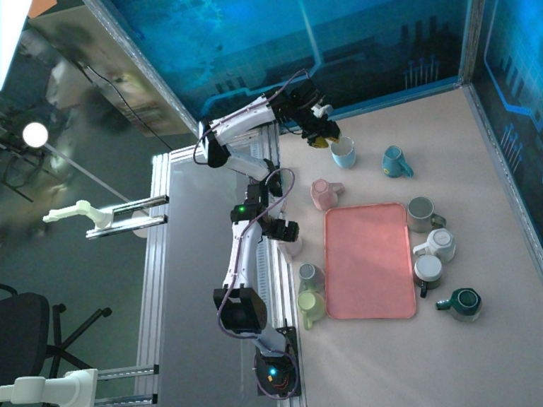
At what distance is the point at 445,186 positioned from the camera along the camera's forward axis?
4.204 ft

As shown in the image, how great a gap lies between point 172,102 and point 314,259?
2.559 ft

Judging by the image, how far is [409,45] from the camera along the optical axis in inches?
51.87

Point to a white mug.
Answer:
(443,249)

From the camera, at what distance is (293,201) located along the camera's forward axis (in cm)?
143.7

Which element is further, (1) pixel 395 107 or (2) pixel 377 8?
(1) pixel 395 107

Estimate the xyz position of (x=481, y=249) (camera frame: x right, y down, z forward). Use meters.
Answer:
(0.628, 0.138, 1.162)

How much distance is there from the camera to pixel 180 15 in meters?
1.161

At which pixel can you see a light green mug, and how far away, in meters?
(312, 309), 1.147 meters

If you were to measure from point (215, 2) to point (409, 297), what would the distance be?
1040 millimetres

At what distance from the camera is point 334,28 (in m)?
1.237

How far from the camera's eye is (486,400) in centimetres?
100.3

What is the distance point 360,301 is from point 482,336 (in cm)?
34.0

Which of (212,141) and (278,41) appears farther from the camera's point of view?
(278,41)

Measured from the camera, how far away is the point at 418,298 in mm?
1159

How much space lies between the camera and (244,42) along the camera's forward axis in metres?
1.261

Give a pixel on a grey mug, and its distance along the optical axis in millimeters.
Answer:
(418,222), 1166 millimeters

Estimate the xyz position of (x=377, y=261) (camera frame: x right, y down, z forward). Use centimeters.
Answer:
(33.9, 18.6, 124.1)

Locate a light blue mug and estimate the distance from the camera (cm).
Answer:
[341, 150], 142.7 cm

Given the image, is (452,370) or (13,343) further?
(13,343)

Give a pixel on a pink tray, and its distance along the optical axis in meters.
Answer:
(363, 263), 1.253 meters

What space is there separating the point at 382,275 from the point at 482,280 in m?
0.278
